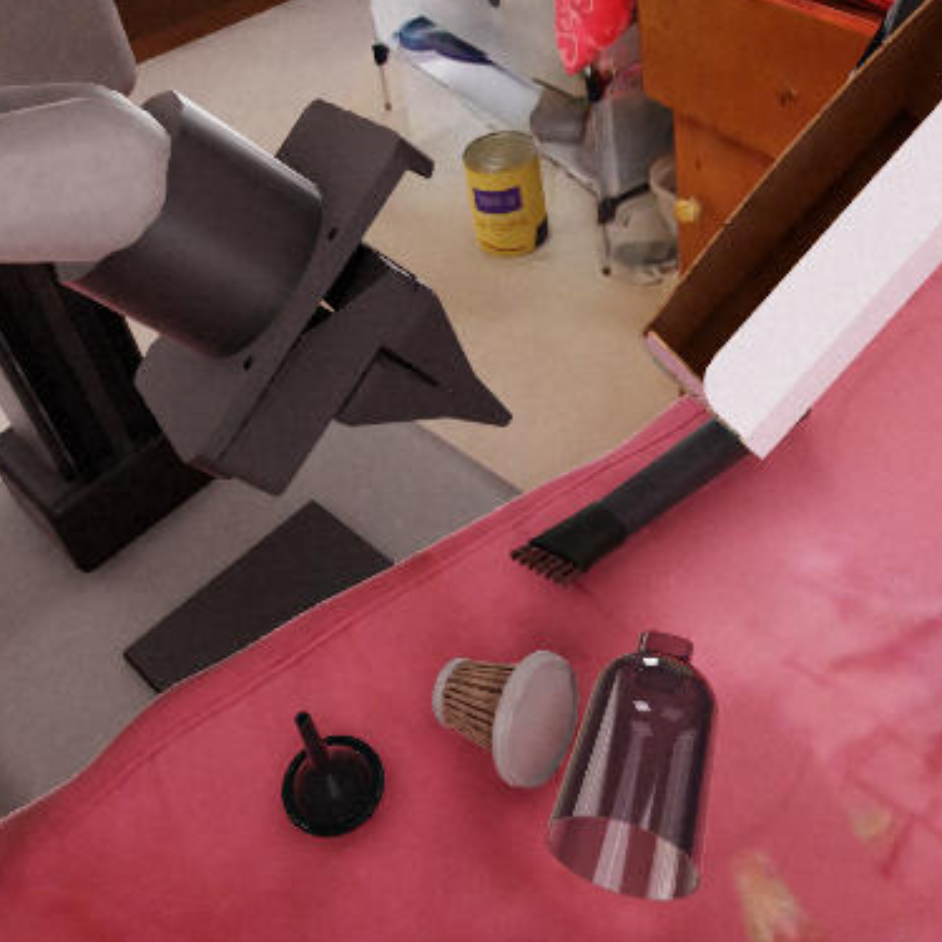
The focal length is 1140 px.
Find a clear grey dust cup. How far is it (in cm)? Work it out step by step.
Pixel: (616, 762)
Edge pixels: (618, 893), (651, 630)
Apparent size = sqrt((651 - 618)^2 + (893 - 630)^2) = 265 px
Real size: about 9.5 cm
Depth = focal length * real size / apparent size = 1140 * 9.5 / 265 = 40.9 cm
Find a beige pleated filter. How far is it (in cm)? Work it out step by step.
Pixel: (526, 724)
Edge pixels: (466, 658), (567, 750)
Apparent size = sqrt((567 - 466)^2 + (750 - 658)^2) = 137 px
Real size: about 5.2 cm
Depth = focal length * real size / apparent size = 1140 * 5.2 / 137 = 43.3 cm
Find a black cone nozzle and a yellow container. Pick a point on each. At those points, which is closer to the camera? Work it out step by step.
Black cone nozzle: at (330, 777), depth: about 43.5 cm
Yellow container: at (506, 217), depth: about 145.6 cm
Compare the depths: 43.5 < 145.6
Closer to the camera: black cone nozzle
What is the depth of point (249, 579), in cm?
92.7
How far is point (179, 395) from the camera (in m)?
0.317
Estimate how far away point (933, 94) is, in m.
0.468
